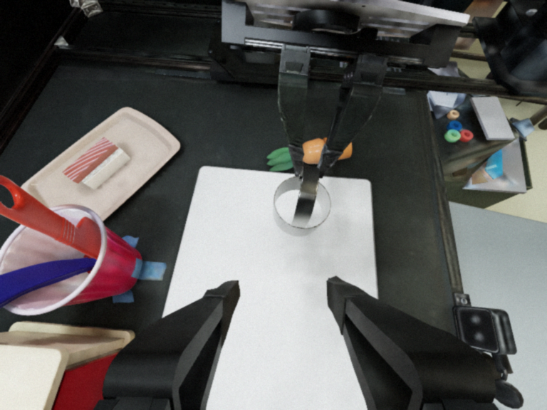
Question: Estimate the distance from the camera to the white sushi rice block at x=119, y=155. Use meters. Roughly is fine. Answer in a sentence.
Answer: The camera is separated from the white sushi rice block at x=119, y=155 by 0.36 m.

Question: What's the depth of pixel x=389, y=108 in this frame? Use meters. Roughly is fine. Answer in a sentence.
Answer: Pixel x=389, y=108 has a depth from the camera of 0.44 m.

Question: In terms of distance from the camera, does pixel x=293, y=193 exceed pixel x=280, y=20? Yes or no?
Answer: Yes.

Question: Tell me the distance from the viewpoint to pixel x=335, y=170. Use meters. Roughly is fine. Answer in a sentence.
Answer: The distance between the lens and pixel x=335, y=170 is 0.38 m.

Question: What's the as-the-crow-flies distance from pixel x=271, y=302 to the white sushi rice block at x=119, y=155? Use meters. Roughly is fine. Answer in a sentence.
Answer: The straight-line distance between pixel x=271, y=302 and the white sushi rice block at x=119, y=155 is 0.32 m.

